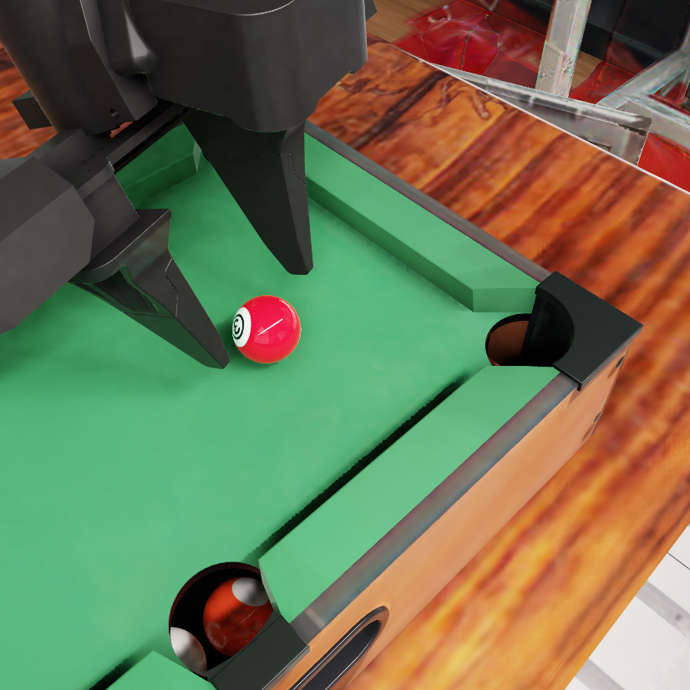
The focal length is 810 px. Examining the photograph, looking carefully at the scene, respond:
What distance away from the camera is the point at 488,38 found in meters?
1.95

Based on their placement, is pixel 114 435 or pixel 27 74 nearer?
pixel 27 74

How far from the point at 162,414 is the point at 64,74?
12.4 cm

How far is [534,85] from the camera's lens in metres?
1.84

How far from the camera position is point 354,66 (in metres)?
0.21

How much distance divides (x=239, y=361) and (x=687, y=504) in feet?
0.62

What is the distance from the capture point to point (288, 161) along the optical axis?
0.28m

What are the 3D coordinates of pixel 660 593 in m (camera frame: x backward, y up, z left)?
(-0.314, -0.093, -0.118)

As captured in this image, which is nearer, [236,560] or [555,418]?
[236,560]

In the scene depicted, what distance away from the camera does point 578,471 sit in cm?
34.3

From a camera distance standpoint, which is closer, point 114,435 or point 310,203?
point 114,435

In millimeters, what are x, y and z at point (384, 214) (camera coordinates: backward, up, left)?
(-340, 56, -17)

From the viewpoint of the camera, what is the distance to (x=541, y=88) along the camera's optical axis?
52.94 inches

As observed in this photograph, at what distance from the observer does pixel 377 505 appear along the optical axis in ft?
0.83

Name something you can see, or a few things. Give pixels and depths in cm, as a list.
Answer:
- red pool ball (278, 329): 28.9 cm

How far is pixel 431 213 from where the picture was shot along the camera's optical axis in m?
0.34

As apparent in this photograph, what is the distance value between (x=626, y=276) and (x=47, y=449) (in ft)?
0.95

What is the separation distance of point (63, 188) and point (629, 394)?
268 millimetres
